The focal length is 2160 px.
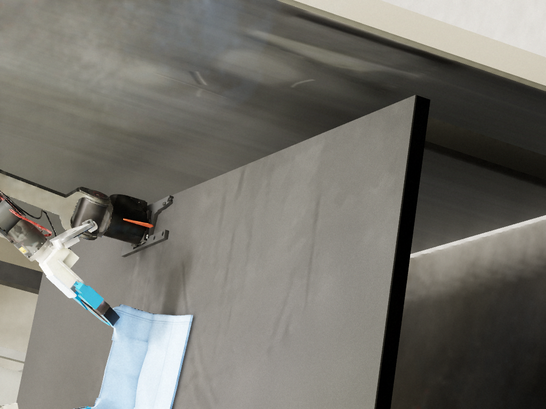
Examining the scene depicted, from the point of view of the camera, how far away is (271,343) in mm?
3976

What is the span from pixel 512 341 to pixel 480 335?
0.14m

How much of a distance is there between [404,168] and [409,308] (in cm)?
141.2

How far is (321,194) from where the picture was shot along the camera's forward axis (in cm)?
395.9

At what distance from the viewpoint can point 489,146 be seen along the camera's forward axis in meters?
3.83

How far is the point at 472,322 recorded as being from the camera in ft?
15.72

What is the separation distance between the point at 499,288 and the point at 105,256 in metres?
0.89

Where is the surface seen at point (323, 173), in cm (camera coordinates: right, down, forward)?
(9.4, -5.7, 397.3)

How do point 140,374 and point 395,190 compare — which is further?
point 140,374

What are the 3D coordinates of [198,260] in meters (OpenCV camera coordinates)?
(-0.151, 0.113, 4.390)

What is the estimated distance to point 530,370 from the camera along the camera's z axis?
4.52 meters

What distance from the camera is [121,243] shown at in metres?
4.81

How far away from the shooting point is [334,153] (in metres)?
3.96

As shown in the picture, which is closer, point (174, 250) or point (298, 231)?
point (298, 231)

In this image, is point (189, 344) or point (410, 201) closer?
point (410, 201)

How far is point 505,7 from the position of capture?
504.3 centimetres

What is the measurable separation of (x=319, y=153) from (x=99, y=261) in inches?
40.66

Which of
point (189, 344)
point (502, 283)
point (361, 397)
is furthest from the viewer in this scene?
point (502, 283)

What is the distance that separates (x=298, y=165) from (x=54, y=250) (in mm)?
592

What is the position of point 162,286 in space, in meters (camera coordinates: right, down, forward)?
(-0.230, 0.172, 4.522)

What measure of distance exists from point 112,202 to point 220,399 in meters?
0.70

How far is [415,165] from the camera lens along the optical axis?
369.8 cm

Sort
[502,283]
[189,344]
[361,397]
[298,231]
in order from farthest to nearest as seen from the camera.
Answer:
[502,283], [189,344], [298,231], [361,397]
